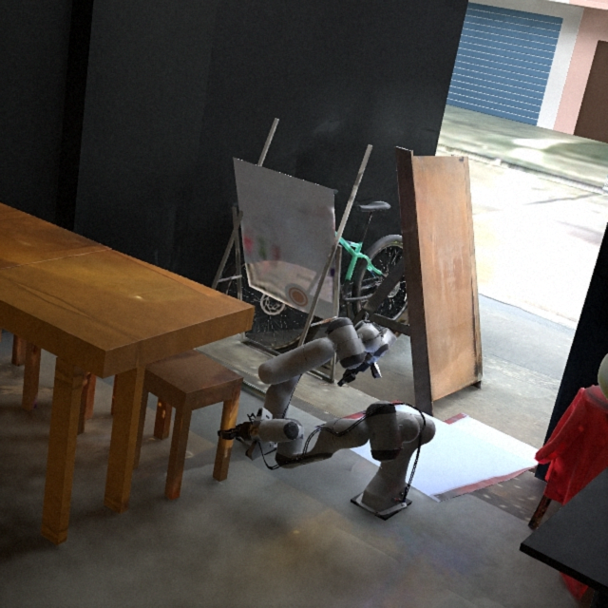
Relative to the camera, pixel (446, 340) sits at a depth of seventeen feet.
The wooden stool seen at (162, 416) sits thirteen feet from the camera.
Along the camera's viewing axis, the brown wooden board seen at (448, 225) is eighteen feet out.
Going straight from the green bicycle seen at (358, 287) to the brown wooden board seen at (448, 225) covers three feet.
From where the picture was taken, the green bicycle seen at (358, 287) is about twenty feet away.
For pixel (421, 321) versus pixel (541, 456), the deeper object is pixel (421, 321).
